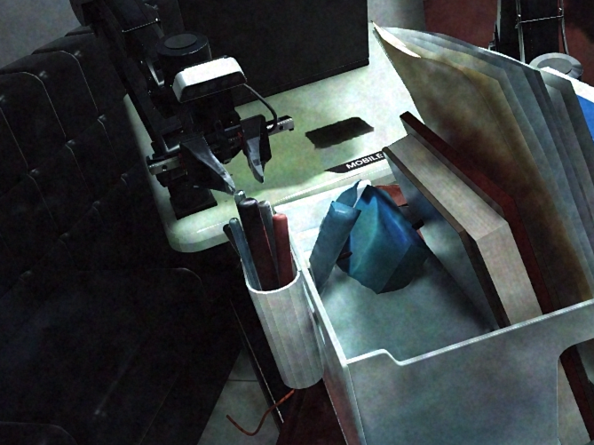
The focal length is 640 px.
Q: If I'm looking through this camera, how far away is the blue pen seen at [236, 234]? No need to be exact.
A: 48 centimeters
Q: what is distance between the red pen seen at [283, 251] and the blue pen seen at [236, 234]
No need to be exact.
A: 4 centimeters
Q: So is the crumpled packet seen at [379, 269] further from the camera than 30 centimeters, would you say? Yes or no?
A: Yes
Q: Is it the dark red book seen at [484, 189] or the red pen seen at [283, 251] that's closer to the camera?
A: The dark red book
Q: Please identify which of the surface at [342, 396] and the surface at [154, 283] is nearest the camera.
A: The surface at [342, 396]
